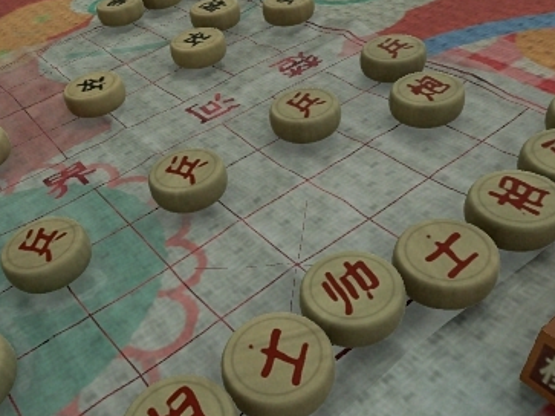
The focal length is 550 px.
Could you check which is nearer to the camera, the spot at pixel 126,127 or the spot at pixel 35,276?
spot at pixel 35,276

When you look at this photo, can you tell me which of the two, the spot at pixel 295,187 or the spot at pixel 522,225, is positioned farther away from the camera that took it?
spot at pixel 295,187

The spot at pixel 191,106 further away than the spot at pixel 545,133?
yes

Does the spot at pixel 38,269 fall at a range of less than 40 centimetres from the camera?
yes

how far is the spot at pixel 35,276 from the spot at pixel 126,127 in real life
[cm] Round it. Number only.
10

